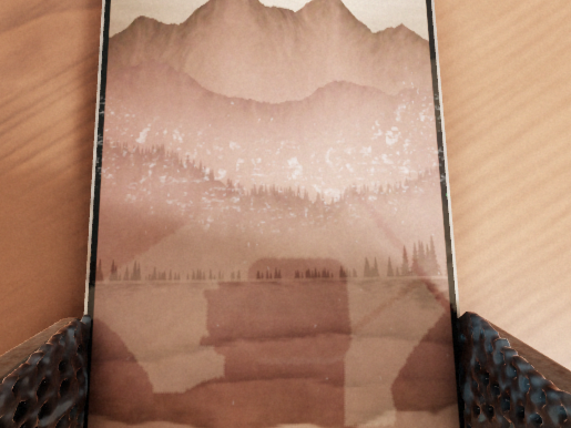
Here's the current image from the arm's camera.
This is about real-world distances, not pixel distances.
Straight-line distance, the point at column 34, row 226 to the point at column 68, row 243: 9 millimetres.
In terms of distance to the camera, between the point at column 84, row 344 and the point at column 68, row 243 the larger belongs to the point at column 68, row 243.
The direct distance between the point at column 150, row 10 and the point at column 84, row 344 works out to 76 millimetres.
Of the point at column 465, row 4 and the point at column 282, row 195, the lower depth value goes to the point at column 282, row 195.
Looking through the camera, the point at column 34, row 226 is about 114 millimetres away.
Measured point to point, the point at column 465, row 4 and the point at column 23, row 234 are 132 millimetres apart.
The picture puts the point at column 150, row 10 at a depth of 108 millimetres.
